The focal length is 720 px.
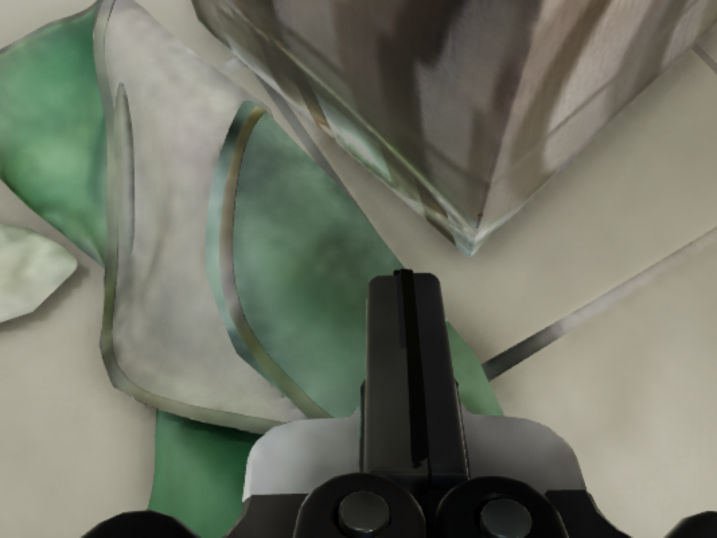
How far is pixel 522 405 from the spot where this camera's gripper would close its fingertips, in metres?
0.07

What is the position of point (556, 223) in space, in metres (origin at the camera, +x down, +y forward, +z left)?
(-0.012, 0.185, -0.051)

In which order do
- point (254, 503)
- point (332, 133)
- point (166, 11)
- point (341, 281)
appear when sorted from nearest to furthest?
point (254, 503)
point (341, 281)
point (332, 133)
point (166, 11)

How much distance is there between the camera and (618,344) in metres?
0.17

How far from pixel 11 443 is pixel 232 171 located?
3.26 inches

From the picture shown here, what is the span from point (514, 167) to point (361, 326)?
4.7 cm

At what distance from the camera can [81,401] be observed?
0.17 meters

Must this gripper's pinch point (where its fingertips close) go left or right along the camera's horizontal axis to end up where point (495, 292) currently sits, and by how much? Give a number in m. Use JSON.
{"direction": "right", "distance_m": 0.027}

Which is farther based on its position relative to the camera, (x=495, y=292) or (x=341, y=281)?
(x=495, y=292)

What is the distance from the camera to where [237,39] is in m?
0.20

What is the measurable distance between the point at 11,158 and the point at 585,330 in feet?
0.50

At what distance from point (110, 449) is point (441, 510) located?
120mm

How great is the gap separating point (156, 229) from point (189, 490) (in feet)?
0.19

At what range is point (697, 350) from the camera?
6.75 inches

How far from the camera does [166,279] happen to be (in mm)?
155

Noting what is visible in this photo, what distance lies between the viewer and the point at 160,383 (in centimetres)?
15.2

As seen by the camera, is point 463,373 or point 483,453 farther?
point 463,373

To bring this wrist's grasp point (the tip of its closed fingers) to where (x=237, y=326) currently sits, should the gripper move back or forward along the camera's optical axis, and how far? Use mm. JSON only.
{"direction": "forward", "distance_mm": 32}

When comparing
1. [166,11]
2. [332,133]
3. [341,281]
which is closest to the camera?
[341,281]

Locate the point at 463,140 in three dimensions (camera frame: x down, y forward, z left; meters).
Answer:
(-0.025, 0.141, -0.021)

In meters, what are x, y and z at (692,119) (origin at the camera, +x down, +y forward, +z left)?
(-0.041, 0.197, -0.092)

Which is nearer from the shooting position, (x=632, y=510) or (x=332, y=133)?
(x=632, y=510)

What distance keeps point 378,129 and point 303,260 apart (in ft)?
0.13

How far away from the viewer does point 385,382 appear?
0.272 ft

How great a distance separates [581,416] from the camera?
0.17 metres

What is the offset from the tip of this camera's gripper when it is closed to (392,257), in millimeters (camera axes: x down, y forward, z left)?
(-11, 45, 0)

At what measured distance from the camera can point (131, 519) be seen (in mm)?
65
